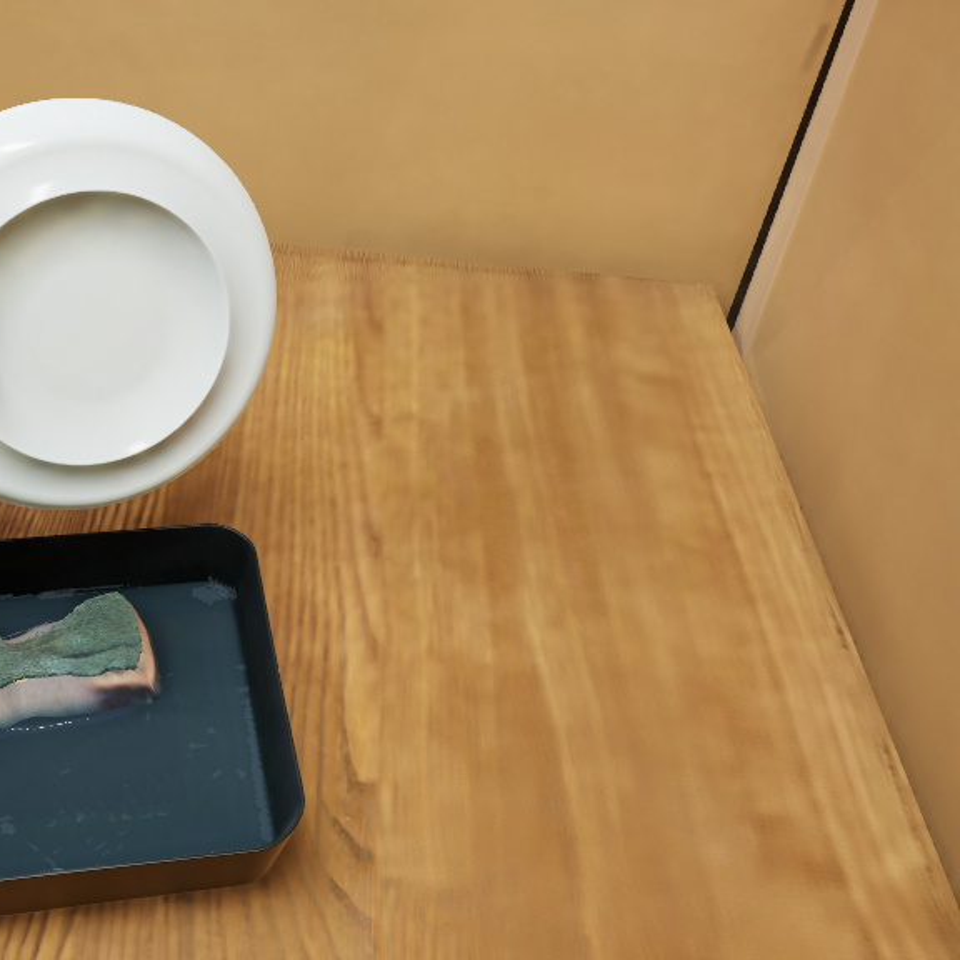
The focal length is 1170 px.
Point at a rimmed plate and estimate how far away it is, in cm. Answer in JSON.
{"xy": [104, 377], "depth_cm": 50.5}
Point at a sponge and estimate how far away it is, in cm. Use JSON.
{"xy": [122, 654], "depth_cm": 53.9}
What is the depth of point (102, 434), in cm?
51.6
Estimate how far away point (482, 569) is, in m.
0.641
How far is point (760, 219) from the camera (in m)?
0.851
